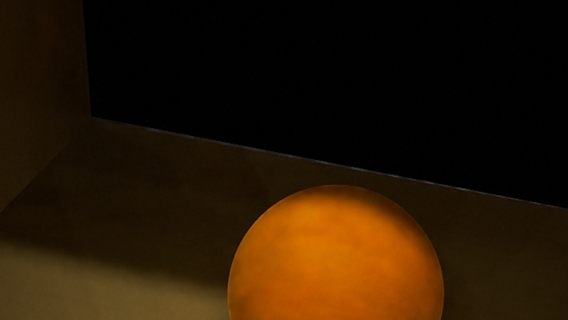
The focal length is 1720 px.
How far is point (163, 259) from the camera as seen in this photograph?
1.259 ft

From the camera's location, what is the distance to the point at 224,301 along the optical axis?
0.37 m

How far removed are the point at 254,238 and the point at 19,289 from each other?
73 mm

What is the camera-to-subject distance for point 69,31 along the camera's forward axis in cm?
41.8

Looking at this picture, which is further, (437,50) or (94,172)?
(94,172)

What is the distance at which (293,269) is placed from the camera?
1.038 ft

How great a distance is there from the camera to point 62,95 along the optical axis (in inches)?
16.57

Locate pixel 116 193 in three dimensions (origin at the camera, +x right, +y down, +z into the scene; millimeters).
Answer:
(-40, 8, 408)

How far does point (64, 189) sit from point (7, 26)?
4.4 cm

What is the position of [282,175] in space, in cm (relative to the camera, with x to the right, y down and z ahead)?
(0.0, 0.4, 41.4)

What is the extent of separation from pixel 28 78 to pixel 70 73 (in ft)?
0.07

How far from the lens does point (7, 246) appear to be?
0.39 metres

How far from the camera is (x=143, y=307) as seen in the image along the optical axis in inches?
14.50

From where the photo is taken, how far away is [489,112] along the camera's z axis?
39.3cm

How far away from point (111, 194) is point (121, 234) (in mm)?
18

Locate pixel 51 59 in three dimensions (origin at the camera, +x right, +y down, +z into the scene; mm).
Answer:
(-56, -24, 412)

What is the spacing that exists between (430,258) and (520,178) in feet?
0.26

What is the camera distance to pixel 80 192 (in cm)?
40.9

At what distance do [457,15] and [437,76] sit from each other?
0.054ft
